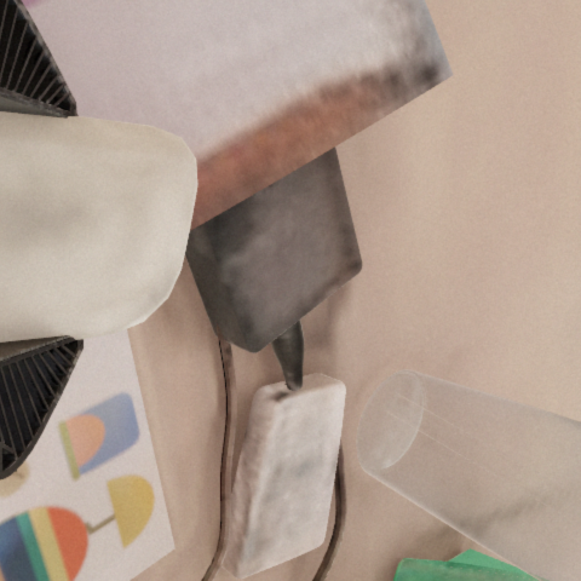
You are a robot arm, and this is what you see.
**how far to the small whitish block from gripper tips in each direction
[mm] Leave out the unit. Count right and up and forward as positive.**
[31, -131, 187]

